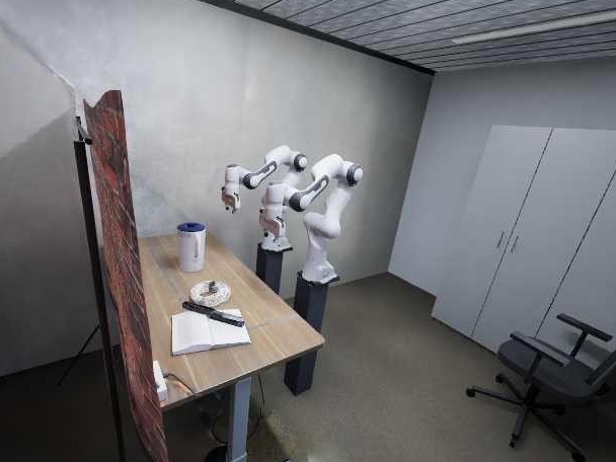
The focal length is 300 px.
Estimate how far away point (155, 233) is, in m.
2.195
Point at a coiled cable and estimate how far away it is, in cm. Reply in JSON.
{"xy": [195, 297], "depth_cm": 143.7}
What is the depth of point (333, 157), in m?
1.540
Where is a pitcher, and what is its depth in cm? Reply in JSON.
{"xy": [189, 240], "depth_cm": 164.6}
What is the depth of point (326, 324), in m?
2.819
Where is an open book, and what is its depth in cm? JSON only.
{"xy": [190, 336], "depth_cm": 117.5}
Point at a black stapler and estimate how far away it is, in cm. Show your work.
Location: (216, 315)
Edges: (182, 304), (244, 323)
Span in the image = √((244 − 182)² + (323 − 304)²) = 65 px
True span ≈ 28.9 cm
Distance from the camera = focal length × true span / span in the image = 300 × 28.9 / 65 = 133.4 cm
